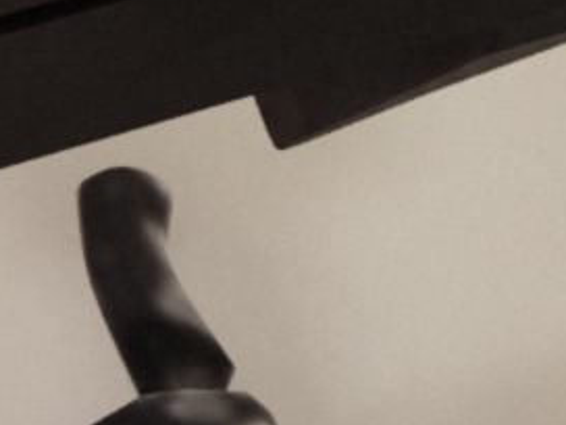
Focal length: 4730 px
Depth of the surface at (446, 32) from the viewer, in cm? Number only.
Answer:
34.8
Looking at this photo, what's the depth of the surface at (107, 292), in cm? Number only.
Answer:
52.2
Judging by depth only, is the surface at (161, 261) nearer to the viewer than the surface at (59, 17)? True or false?
Answer:
False
How far away from the viewer does the surface at (19, 119) sit, in cm? Number only.
Answer:
33.8
What's the distance to the surface at (248, 46) from the camera position, in cm? Number only.
Answer:
34.2
Please estimate how far the surface at (107, 292) lies from the surface at (248, 46). Answer in cm. Number only.
Answer:
18.2
does the surface at (105, 90) sit further than 44cm away from the lens
True or false?
Answer:
False
